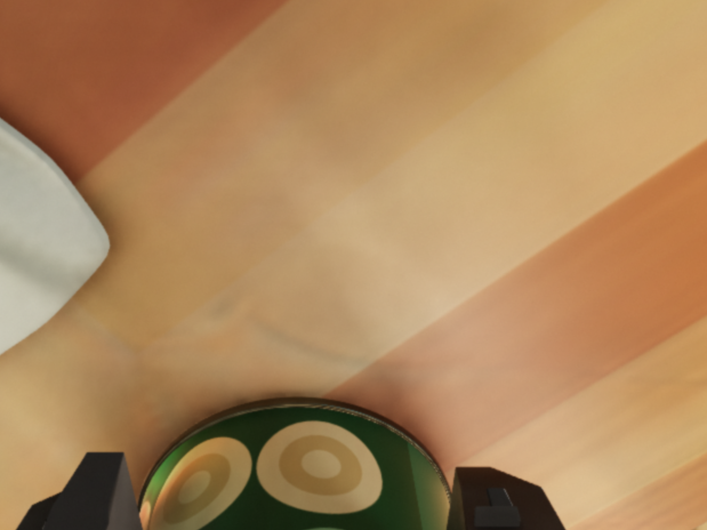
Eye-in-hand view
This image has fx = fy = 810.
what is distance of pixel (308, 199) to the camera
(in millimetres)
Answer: 134 millimetres.
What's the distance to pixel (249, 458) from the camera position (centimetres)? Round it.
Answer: 14 centimetres.
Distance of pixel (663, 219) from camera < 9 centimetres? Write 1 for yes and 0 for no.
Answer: 0
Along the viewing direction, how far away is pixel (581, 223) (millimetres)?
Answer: 139 millimetres.
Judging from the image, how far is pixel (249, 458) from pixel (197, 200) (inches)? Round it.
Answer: 2 inches.
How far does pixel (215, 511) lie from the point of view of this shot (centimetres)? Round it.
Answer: 13 centimetres.
